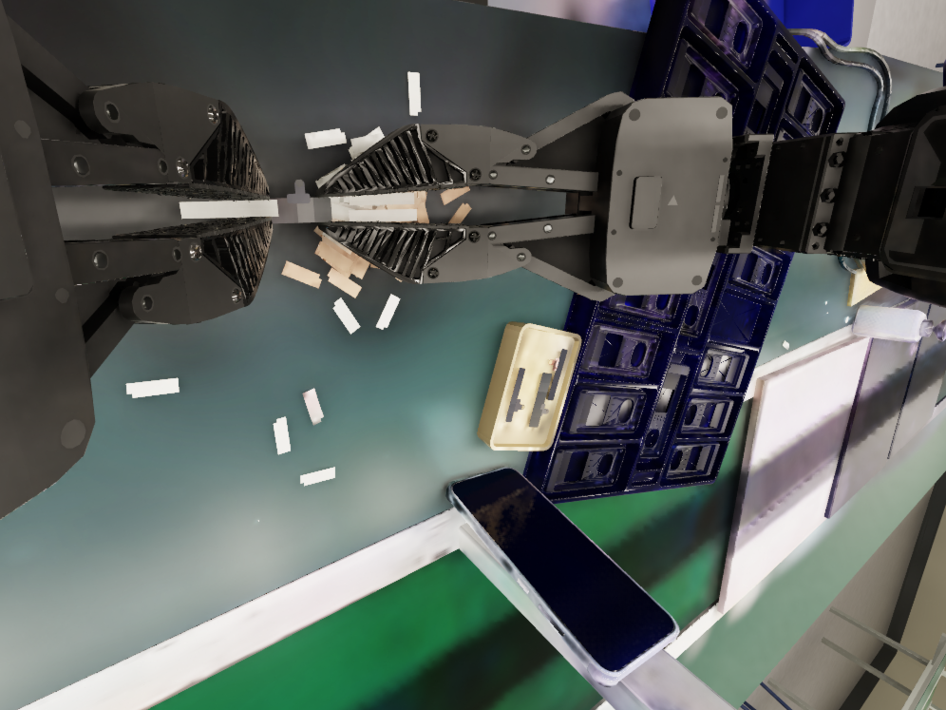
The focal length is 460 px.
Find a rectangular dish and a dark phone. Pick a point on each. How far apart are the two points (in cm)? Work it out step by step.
Rectangular dish: at (534, 350), depth: about 35.2 cm
Dark phone: at (551, 577), depth: about 28.8 cm
Difference in the image plane: about 14.1 cm
Depth difference = 35.2 - 28.8 = 6.4 cm
Distance = sqrt(difference in the image plane^2 + depth difference^2) = sqrt(14.1^2 + 6.4^2) = 15.5 cm
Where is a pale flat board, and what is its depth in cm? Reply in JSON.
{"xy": [784, 508], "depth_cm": 75.2}
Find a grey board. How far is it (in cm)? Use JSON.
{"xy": [874, 440], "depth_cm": 93.8}
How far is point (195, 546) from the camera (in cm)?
26.3
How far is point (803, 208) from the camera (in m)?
0.172
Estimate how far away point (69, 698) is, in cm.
24.5
